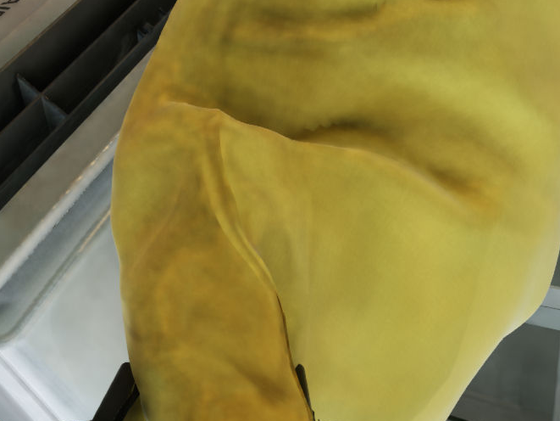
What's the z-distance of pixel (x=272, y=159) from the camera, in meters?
Around 0.168 meters.
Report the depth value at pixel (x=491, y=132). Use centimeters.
Around 24.2 centimeters.
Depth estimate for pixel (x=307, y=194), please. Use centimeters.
Around 17.3 centimeters.
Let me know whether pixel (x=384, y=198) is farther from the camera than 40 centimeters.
No.
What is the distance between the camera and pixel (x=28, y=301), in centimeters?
Around 27.4 centimeters.
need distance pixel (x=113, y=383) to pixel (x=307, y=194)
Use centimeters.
Around 7.5 centimeters.
